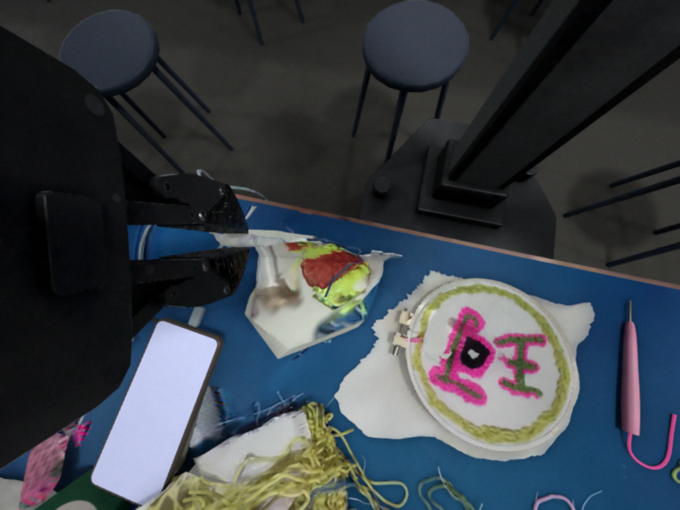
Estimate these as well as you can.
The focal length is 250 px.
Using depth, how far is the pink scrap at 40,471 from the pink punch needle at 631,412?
22.2 in
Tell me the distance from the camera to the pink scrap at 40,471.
The camera is 9.1 in from the pink scrap at 40,471.
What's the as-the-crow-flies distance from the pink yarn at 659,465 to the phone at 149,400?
About 19.4 in apart.
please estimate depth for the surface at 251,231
About 9.2 in.
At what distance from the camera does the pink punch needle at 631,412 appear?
The pink punch needle at 631,412 sits about 9.4 in away.
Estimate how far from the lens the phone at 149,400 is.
9.3 in.
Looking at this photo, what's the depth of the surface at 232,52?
I'd estimate 50.0 in.
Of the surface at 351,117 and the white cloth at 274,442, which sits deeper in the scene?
That would be the surface at 351,117.
